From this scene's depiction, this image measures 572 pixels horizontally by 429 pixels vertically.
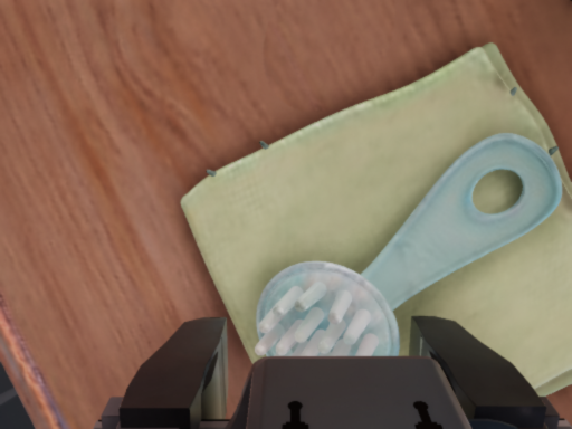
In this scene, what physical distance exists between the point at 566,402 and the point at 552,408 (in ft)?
0.210

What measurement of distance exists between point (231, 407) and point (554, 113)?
0.135 m

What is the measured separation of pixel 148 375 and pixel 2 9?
13.5 cm

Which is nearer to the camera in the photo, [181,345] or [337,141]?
[181,345]

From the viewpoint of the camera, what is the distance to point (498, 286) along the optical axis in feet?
0.522

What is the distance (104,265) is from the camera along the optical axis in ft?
0.590

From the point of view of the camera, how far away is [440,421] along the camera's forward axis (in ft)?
0.219

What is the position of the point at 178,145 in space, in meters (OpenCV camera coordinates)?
(-0.035, -0.022, 0.175)

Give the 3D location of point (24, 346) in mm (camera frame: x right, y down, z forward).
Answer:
(-88, 44, 184)

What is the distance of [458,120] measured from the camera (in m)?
0.158

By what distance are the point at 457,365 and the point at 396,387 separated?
0.052 metres

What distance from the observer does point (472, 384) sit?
113 millimetres

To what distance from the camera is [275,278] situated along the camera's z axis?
0.153 m

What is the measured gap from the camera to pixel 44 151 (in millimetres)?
180

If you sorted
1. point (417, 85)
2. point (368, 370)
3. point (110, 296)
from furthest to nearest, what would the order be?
point (110, 296) → point (417, 85) → point (368, 370)

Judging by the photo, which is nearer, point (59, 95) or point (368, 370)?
point (368, 370)

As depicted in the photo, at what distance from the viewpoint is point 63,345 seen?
0.598ft
